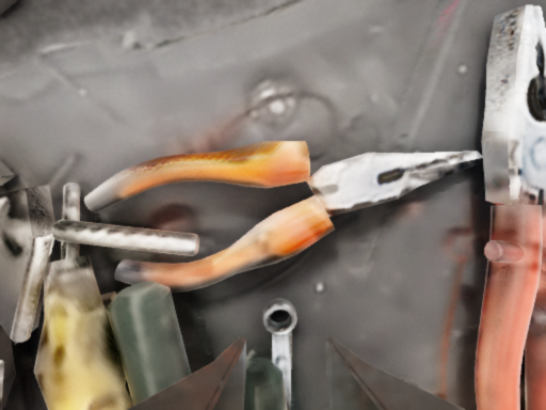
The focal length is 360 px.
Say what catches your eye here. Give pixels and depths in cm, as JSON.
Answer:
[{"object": "small ring spanner", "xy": [279, 350], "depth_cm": 16.1}, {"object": "orange needle nose pliers", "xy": [366, 174], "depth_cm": 13.6}, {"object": "green screwdriver", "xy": [163, 365], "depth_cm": 12.5}]

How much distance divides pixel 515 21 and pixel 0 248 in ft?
0.65

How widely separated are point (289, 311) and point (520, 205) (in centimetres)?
9.8

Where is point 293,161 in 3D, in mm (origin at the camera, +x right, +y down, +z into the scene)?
(8, -16, 131)

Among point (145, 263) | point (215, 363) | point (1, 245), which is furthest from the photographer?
point (145, 263)

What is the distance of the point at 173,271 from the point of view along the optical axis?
14.4 centimetres

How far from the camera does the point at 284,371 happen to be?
0.16 m

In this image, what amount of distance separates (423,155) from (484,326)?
69 mm

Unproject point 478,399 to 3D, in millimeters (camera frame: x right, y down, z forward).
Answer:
(81, 76, 140)

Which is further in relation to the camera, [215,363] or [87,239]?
[87,239]

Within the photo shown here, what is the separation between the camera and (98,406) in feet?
0.39

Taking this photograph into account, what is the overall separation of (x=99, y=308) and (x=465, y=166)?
15.2 centimetres

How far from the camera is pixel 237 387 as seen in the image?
10.0 cm

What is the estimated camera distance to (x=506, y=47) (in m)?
0.13

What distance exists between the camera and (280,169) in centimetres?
13.1

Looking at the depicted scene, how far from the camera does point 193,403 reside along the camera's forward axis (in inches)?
2.83

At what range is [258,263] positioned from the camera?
139mm
